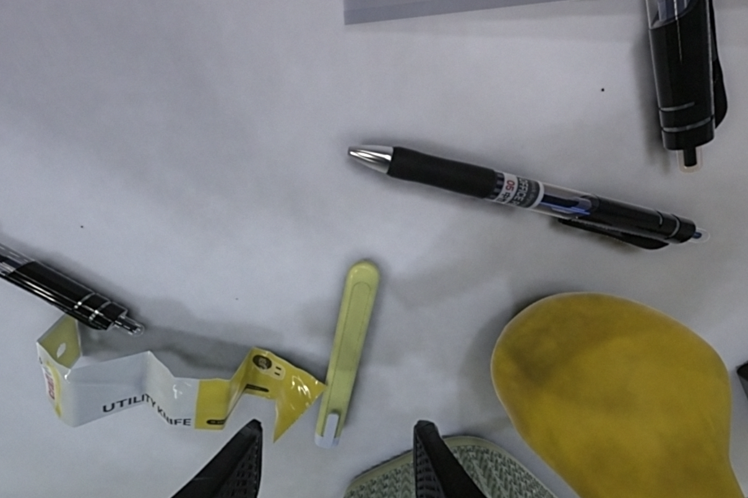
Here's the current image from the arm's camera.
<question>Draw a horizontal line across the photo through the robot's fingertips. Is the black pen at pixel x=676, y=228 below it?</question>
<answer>No.</answer>
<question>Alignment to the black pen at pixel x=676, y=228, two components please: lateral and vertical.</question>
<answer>0.129 metres to the right and 0.072 metres up should do it.</answer>
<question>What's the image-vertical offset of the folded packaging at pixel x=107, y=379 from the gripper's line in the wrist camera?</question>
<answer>Roughly 0.006 metres up.</answer>
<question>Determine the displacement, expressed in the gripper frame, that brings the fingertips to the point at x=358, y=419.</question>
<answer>The TCP reaches the point at x=358, y=419 after a tool-frame translation of 0.006 metres to the right, 0.050 metres down and 0.083 metres forward.</answer>
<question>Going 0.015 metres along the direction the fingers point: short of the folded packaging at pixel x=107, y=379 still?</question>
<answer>Yes.</answer>
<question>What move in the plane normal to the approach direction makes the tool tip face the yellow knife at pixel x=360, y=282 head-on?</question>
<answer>Move 0.007 metres to the right and 0.048 metres up to align with the yellow knife at pixel x=360, y=282.</answer>
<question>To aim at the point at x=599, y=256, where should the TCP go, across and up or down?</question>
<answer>It needs 0.115 metres to the right and 0.059 metres up.</answer>
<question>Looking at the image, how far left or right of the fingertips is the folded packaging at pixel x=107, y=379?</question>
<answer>Roughly 0.104 metres to the left for the folded packaging at pixel x=107, y=379.</answer>
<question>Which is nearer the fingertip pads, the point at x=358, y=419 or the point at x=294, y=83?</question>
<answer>Should be the point at x=358, y=419.</answer>
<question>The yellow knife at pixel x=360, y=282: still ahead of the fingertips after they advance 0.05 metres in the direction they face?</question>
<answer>No.</answer>
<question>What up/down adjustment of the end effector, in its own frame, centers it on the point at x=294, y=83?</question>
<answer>The TCP, moving up or down in the gripper's frame to center on the point at x=294, y=83, needs to go 0.123 metres up.</answer>
